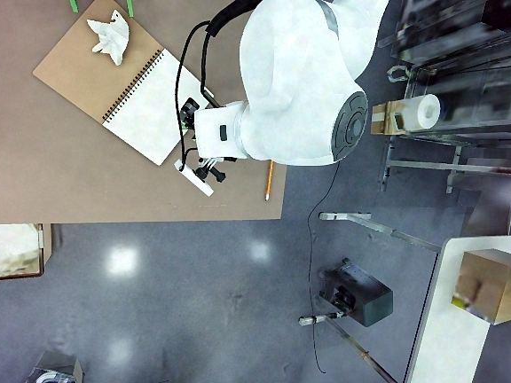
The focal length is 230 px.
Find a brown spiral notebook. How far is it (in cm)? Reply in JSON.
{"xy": [77, 70], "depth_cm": 44.8}
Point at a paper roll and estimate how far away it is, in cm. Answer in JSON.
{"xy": [422, 114], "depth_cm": 156.3}
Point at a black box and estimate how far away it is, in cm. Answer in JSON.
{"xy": [352, 300], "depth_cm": 166.4}
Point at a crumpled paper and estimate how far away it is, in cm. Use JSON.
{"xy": [119, 38], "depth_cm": 43.4}
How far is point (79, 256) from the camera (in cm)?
132.4
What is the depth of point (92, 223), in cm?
131.8
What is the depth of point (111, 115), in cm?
47.6
